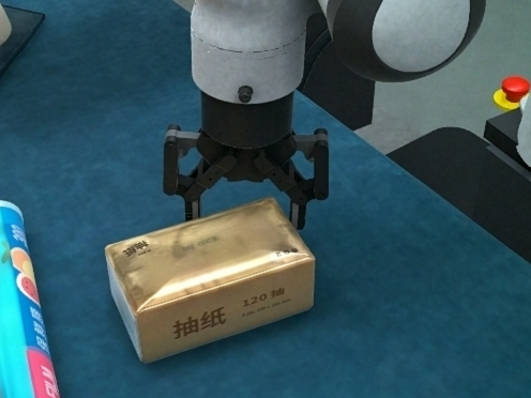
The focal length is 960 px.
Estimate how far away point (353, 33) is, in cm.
61.7
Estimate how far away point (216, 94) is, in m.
0.73
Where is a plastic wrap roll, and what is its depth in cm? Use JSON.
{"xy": [5, 316], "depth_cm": 79.8}
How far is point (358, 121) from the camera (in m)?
1.44
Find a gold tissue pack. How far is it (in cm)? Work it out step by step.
Location: (259, 277)
Edge pixels: (117, 307), (305, 245)
Size in pixels = √((305 − 117)² + (307 − 245)²) = 198 px
Actual size ≈ 16.7 cm
Depth = focal length × actual size ÷ size in pixels = 960 × 16.7 ÷ 198 = 81.0 cm
